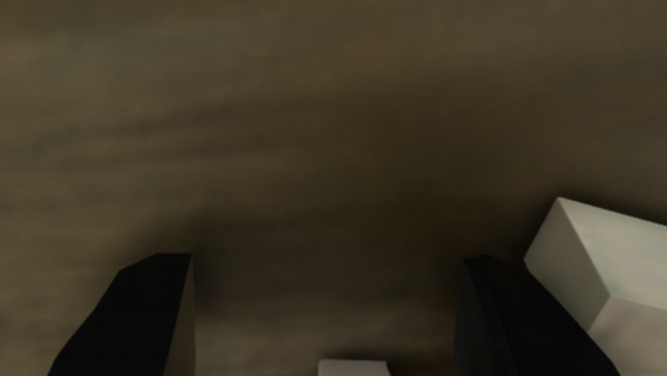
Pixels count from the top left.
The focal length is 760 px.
Q1. Which one is closer up, the spot at 590,260 or the spot at 414,309?
A1. The spot at 590,260.

Q2. distance from the spot at 590,260 to the spot at 414,309, in cm?
A2. Approximately 4 centimeters.

Q3. How much distance separates the camera from the spot at 283,306, in cm?
A3. Approximately 16 centimeters.

Q4. How much more distant than the spot at 576,284 is the spot at 67,263, in cm?
A4. Approximately 2 centimeters.

Q5. What is the true 3D distance from the spot at 533,161 to the spot at 283,306, in cm?
A5. Approximately 6 centimeters.

Q6. Of the spot at 499,345 and the spot at 533,161, which is a longer way from the camera?
A6. The spot at 533,161.

Q7. Tell me the distance between the spot at 576,284 and the spot at 499,345. Report lengths in cm.
A7. Approximately 2 centimeters.

